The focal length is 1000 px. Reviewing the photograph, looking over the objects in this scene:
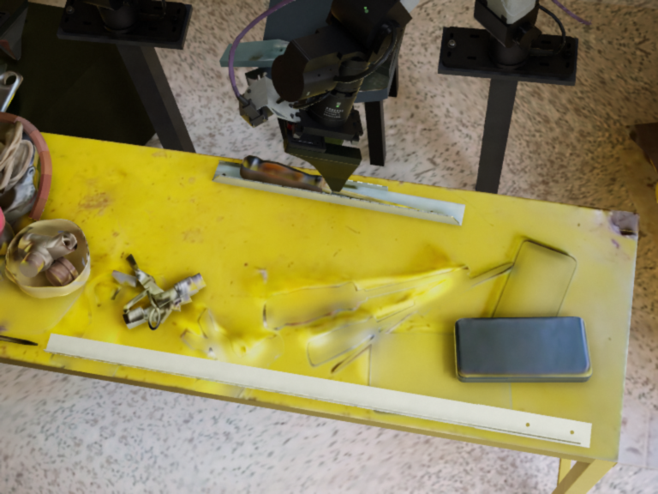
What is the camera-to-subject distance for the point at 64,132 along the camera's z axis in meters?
1.890

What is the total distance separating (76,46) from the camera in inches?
73.26

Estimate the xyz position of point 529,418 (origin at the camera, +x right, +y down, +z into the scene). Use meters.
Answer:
(0.267, 0.228, 1.328)

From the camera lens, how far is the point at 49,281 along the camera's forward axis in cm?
145.3

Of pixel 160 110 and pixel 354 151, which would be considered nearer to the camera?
pixel 354 151

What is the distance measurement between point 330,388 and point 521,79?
0.565m

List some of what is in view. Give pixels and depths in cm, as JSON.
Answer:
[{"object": "grey metal rail", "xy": [441, 213], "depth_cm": 145.4}, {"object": "long pale metal strip", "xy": [117, 352], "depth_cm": 140.4}, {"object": "metal fitting", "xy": [132, 320], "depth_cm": 139.9}, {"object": "pipe tee fitting", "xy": [46, 252], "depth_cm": 140.7}, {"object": "reddish-brown hose", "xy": [38, 204], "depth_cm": 148.6}, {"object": "dark blue-grey case", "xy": [512, 360], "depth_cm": 133.1}]

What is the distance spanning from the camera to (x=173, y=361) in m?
1.393

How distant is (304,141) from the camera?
126.3 cm

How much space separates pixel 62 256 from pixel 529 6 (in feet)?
2.439

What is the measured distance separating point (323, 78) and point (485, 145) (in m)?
0.669

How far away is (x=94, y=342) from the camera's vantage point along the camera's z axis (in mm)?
1412

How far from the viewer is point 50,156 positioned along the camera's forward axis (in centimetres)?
150.6

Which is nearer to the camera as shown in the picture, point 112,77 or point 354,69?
point 354,69

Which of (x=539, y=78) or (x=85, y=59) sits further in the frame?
(x=85, y=59)

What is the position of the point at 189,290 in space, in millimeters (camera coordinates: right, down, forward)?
(-196, 61, 1411)

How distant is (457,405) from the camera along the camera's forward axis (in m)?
1.342
